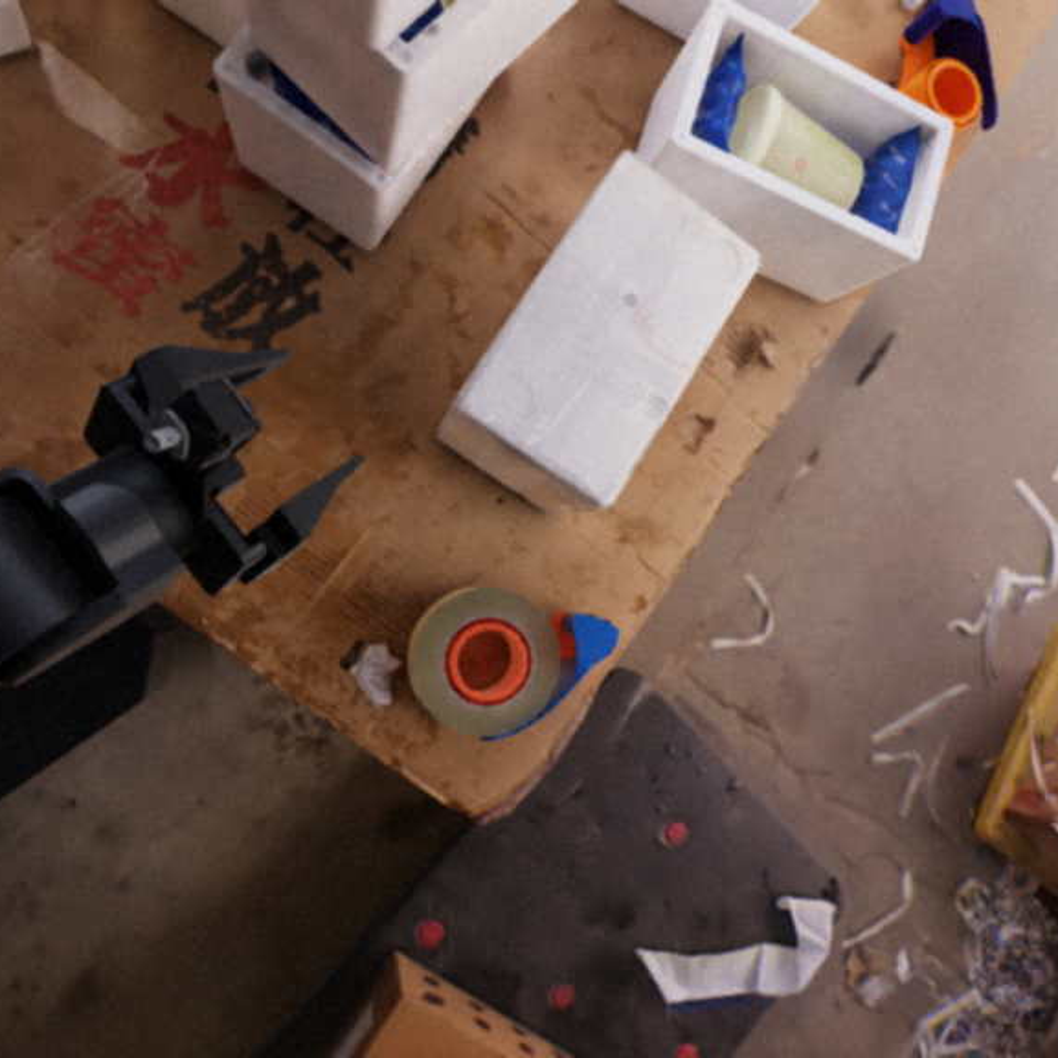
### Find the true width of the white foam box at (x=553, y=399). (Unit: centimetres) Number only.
14.5

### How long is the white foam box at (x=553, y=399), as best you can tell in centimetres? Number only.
28.7

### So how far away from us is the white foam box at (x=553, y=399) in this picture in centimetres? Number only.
69.4

